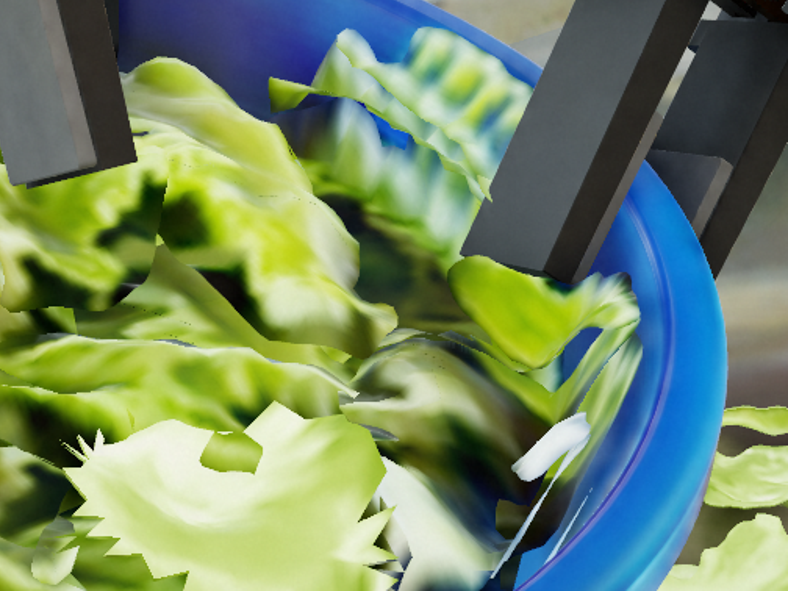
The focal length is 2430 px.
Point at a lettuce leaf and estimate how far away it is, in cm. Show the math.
Pixel: (161, 505)
Edge pixels: (81, 495), (373, 495)
Size in pixels = 373 - 81 = 292 px
Physical size ≈ 4.5 cm
Depth = focal length × physical size / size in pixels = 2430 × 4.5 / 292 = 37.4 cm
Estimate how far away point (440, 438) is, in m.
0.402
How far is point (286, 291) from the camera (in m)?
0.405
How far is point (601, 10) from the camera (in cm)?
45.9
